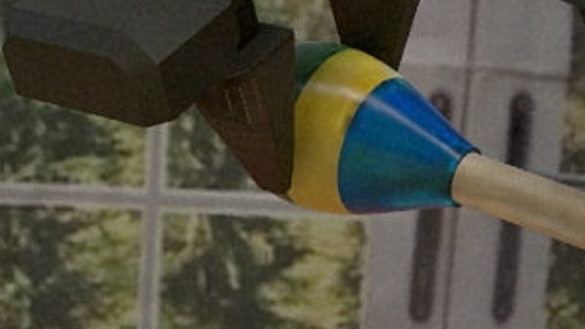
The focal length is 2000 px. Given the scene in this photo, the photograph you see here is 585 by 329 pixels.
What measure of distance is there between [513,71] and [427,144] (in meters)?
0.46

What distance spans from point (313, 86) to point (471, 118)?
454mm

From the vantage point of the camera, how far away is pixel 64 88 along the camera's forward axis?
56.1 centimetres

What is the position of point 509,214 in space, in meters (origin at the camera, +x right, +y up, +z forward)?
(0.066, -0.015, 0.612)

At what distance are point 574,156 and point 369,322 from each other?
0.471 ft

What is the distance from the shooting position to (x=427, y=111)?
631 millimetres

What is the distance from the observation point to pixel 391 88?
63.2cm

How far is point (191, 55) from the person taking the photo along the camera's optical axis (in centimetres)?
54.9

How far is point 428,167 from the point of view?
0.62 meters

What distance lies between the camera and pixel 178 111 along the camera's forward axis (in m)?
0.55

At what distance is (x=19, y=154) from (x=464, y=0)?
0.815ft

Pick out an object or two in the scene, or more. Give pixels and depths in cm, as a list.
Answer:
- multicoloured maraca [400, 135]: 62.3 cm

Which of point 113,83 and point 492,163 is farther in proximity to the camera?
point 492,163

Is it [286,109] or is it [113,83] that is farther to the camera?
[286,109]

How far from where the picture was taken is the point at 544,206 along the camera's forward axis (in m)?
0.60

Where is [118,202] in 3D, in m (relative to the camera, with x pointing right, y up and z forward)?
(-0.092, -0.020, 1.061)

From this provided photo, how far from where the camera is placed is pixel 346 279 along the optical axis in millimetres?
1085

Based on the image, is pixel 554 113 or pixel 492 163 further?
pixel 554 113
